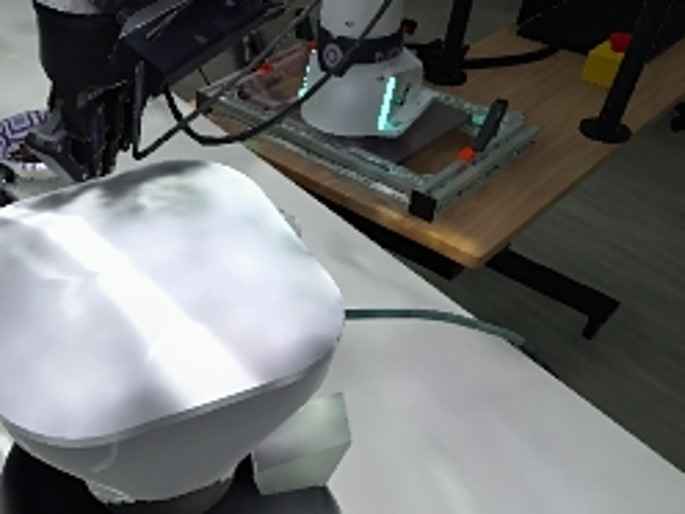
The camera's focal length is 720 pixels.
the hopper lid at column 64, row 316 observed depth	21.0 cm
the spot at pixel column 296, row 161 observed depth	113.0 cm
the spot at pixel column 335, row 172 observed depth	109.9 cm
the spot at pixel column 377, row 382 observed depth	67.3 cm
